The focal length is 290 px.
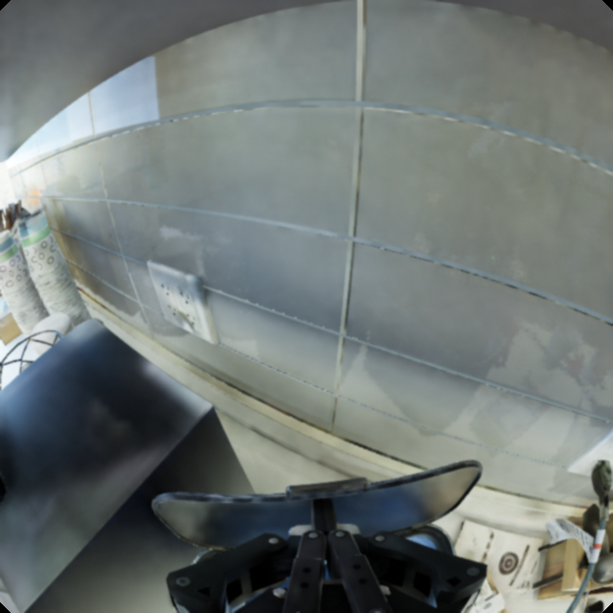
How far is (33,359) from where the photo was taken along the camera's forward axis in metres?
0.61

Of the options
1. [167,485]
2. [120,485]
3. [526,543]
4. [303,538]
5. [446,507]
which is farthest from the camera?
[526,543]

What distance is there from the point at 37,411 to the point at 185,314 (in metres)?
0.27

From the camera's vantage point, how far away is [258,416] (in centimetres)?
46.1

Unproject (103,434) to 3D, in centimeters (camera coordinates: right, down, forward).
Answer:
(-14.7, 9.3, 16.4)

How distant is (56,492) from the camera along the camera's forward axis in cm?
11.9

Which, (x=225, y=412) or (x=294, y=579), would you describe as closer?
(x=294, y=579)

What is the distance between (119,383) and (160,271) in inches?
8.87

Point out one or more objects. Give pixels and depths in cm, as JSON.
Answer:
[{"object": "coffee pod carousel", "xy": [58, 334], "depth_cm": 32.0}]

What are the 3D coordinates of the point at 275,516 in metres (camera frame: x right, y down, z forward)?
(-0.021, 0.140, 0.160)

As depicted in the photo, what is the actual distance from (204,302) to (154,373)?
0.559 feet

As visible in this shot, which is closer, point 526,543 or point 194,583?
point 194,583

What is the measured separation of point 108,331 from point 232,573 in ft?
0.84

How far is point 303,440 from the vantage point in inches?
17.07

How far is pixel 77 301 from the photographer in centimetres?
48.9

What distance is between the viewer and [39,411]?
0.548 ft

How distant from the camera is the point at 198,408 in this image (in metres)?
0.19

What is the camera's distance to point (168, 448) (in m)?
0.16
